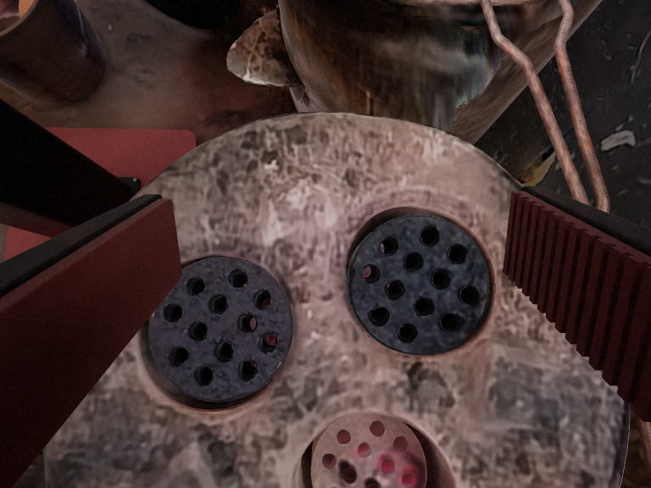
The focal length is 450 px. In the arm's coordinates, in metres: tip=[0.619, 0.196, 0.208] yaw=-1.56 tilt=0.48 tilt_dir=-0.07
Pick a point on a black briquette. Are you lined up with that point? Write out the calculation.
Black briquette: at (453, 284)
Where the gripper would land: (326, 278)
Offset right in the image ≈ 0.091 m
Offset up in the image ≈ -0.007 m
Image right, in the arm's axes = (cos(yaw), sin(yaw)) = (cos(-1.56), sin(-1.56)) = (0.011, -1.000)
Image up, in the arm's axes = (-sin(yaw), cos(yaw)) = (1.000, 0.011)
Move = offset right · image right + offset up · image up = 0.091 · (0.011, -1.000) + (-0.007) · (1.000, 0.011) = (-0.006, -0.091) m
New position = tip + move = (0.619, 0.196) + (-0.006, -0.091) = (0.613, 0.105) m
Distance to move = √((-0.006)² + (-0.091)²) = 0.091 m
Lined up (within 0.02 m)? 0.091 ≥ 0.02, so no
